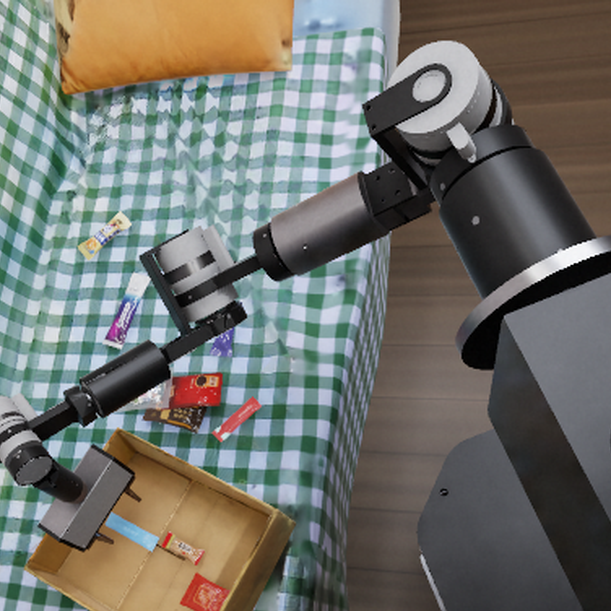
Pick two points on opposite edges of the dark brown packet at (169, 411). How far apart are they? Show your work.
Actual size: about 9.8 cm
Edge pixels: (151, 407), (203, 420)
Size in the image = sqrt((203 - 151)^2 + (420 - 407)^2) = 54 px
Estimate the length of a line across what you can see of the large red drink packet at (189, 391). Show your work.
Actual size: about 9.1 cm
Edge pixels: (170, 393), (220, 388)
Size in the image = sqrt((220 - 170)^2 + (393 - 388)^2) = 50 px
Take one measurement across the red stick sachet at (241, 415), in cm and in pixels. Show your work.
Actual size: about 9.4 cm
Edge pixels: (216, 437), (257, 401)
Size in the image = sqrt((257 - 216)^2 + (437 - 401)^2) = 55 px
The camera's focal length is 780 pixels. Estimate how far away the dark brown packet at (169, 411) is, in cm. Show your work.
Depth = focal length * actual size / size in the image = 780 * 9.8 / 54 = 141.6 cm
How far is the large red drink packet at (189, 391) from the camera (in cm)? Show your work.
Depth = focal length * actual size / size in the image = 780 * 9.1 / 50 = 142.0 cm
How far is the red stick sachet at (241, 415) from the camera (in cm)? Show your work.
Depth = focal length * actual size / size in the image = 780 * 9.4 / 55 = 133.3 cm
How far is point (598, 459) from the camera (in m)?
0.595
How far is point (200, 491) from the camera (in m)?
1.304
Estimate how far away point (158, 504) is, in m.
1.309
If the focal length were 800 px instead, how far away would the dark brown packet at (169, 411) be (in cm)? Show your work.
Depth = focal length * actual size / size in the image = 800 * 9.8 / 54 = 145.2 cm
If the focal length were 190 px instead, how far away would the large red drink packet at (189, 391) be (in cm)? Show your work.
Depth = focal length * actual size / size in the image = 190 * 9.1 / 50 = 34.6 cm
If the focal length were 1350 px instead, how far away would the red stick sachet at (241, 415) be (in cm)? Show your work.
Depth = focal length * actual size / size in the image = 1350 * 9.4 / 55 = 230.7 cm
